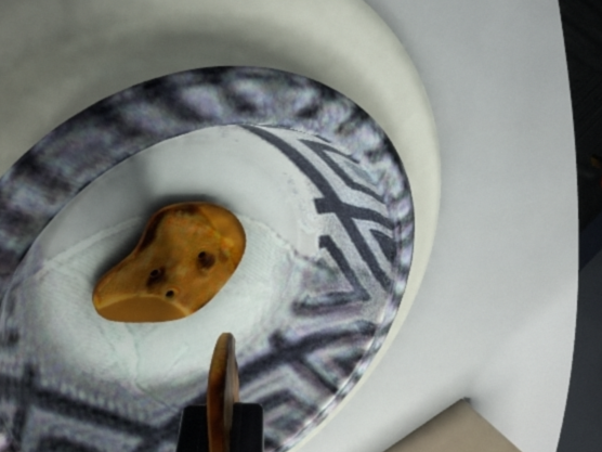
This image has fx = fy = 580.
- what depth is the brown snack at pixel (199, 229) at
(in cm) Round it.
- 18 cm.
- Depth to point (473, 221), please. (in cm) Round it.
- 28 cm.
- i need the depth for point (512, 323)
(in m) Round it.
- 0.34 m.
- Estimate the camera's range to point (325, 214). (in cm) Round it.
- 21 cm.
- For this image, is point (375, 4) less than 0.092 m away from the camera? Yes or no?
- No.
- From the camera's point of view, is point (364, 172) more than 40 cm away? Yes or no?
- No.
